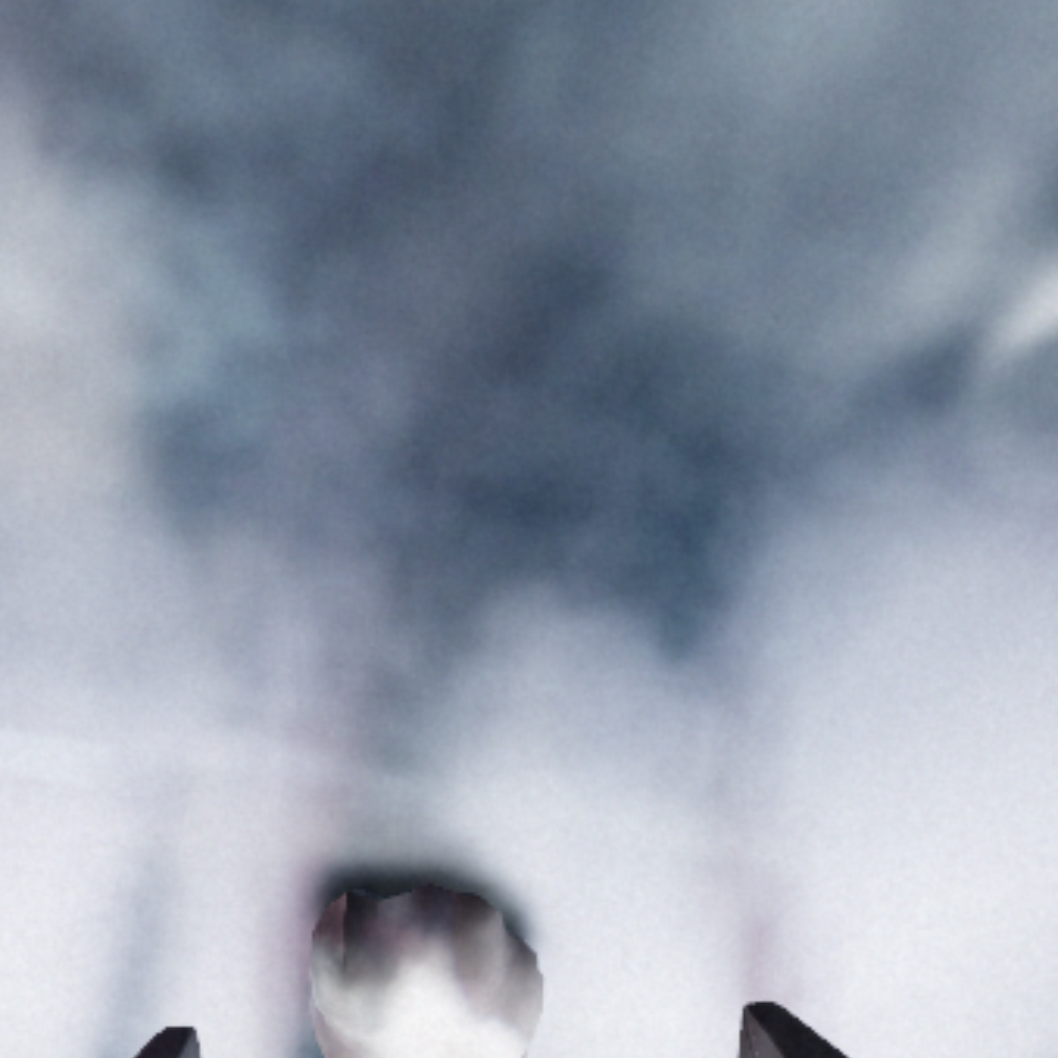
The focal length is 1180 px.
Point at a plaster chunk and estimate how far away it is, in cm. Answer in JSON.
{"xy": [435, 984], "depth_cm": 12.2}
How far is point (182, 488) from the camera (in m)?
0.078
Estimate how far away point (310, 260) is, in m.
0.065
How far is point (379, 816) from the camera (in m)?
0.113
